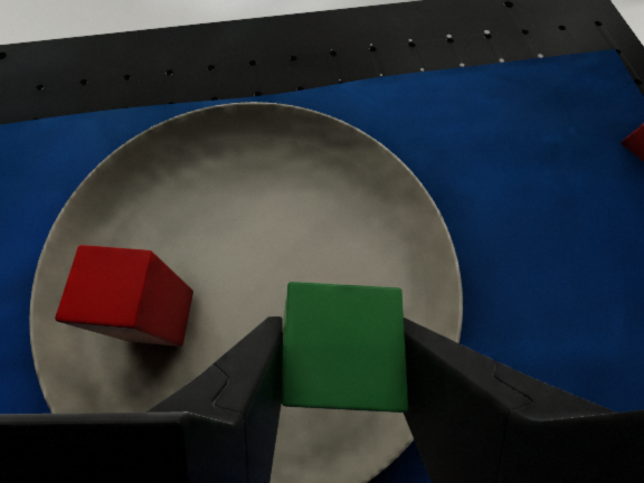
The green block at (361,351) appears at a camera distance of 87 mm.
Taking depth into account, the red block at (145,313) and the green block at (361,351) are 86 mm apart.
The distance between the lens and the red block at (145,313) is 131 mm.
The actual distance between point (140,124) and point (365,170) is close to 146 mm.
